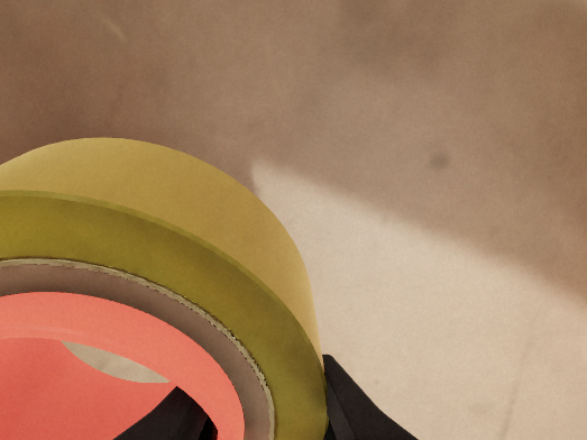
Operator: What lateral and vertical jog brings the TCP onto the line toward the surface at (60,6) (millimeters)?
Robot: Go 76 mm to the left and 92 mm up.
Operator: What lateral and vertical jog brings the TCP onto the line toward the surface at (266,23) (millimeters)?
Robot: Go 1 mm to the left and 86 mm up.
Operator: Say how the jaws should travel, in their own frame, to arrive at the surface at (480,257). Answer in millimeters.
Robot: Using the gripper's own axes, the move from the fingertips to the surface at (480,257) is 102 mm to the right, 11 mm down and 91 mm forward.
